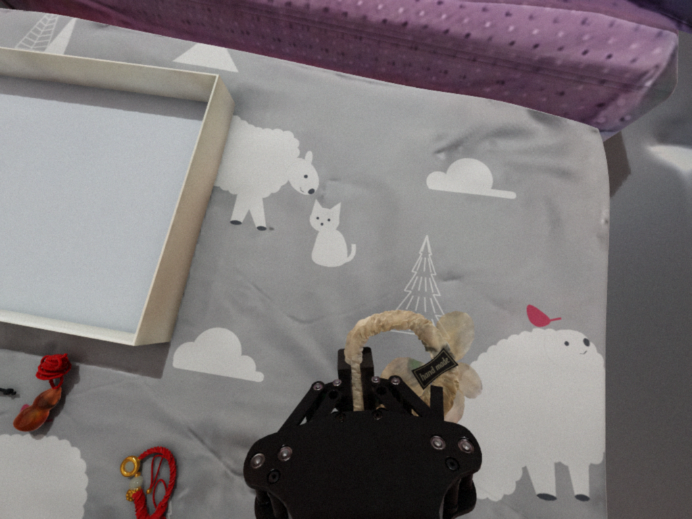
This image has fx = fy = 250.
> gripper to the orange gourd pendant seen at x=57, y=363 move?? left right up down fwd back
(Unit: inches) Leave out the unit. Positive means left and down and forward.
[9.2, 1.1, 1.3]
